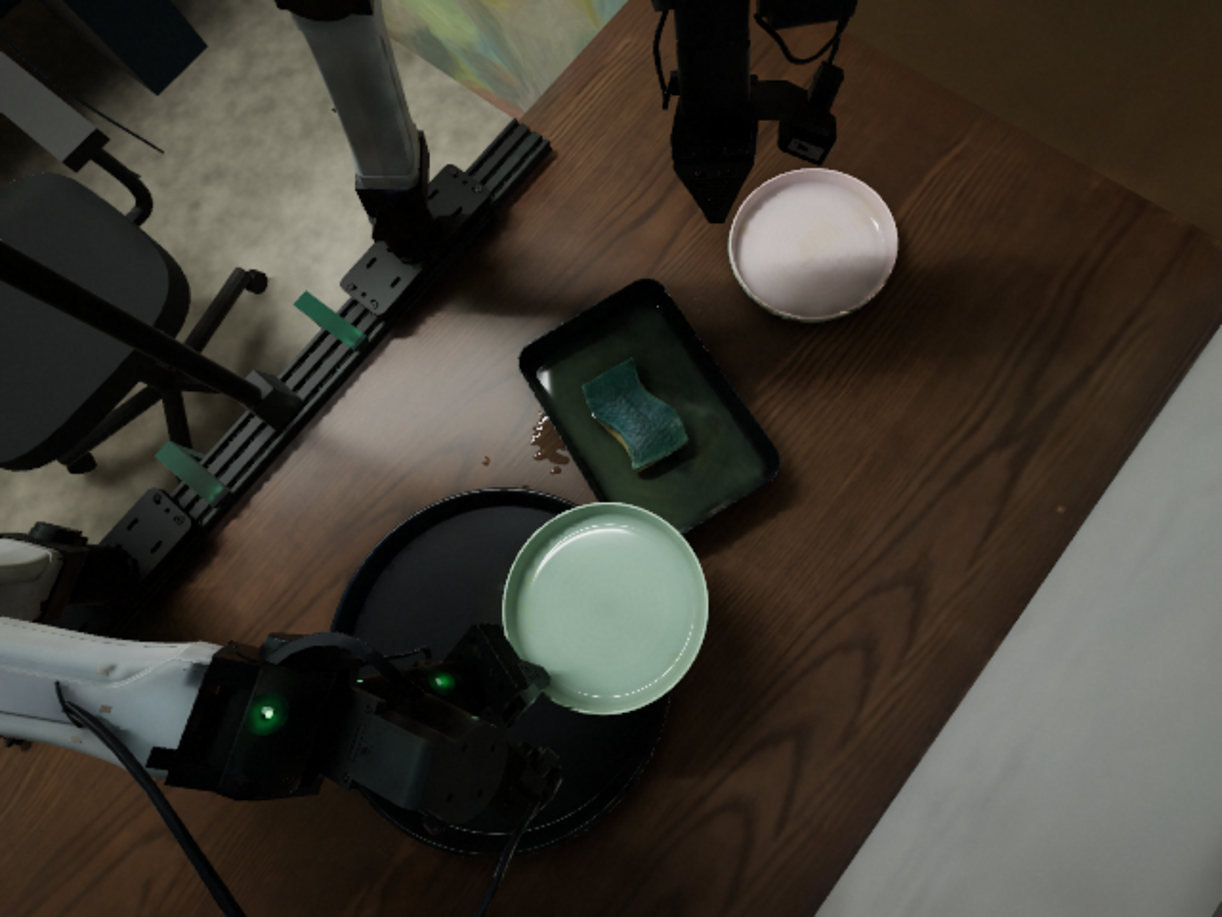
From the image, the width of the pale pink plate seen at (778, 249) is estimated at 185 mm.
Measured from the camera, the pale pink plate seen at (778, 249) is 777 mm away.
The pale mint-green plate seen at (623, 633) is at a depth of 598 mm.
